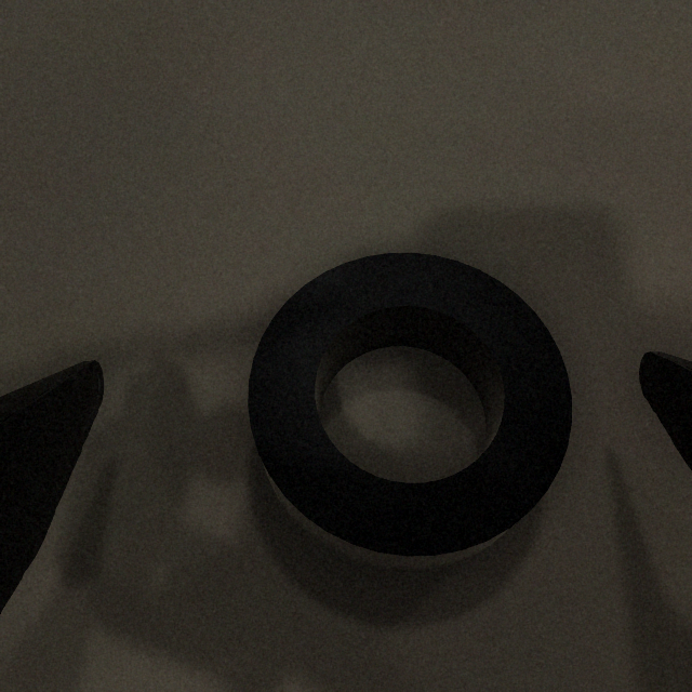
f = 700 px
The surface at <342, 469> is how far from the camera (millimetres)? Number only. 119
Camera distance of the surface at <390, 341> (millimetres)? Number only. 146
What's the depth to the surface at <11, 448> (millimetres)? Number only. 89
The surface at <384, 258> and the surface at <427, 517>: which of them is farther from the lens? surface at <384, 258>
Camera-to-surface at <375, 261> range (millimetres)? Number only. 136
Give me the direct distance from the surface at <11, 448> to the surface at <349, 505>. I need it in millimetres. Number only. 53
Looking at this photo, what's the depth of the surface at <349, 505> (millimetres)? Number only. 116
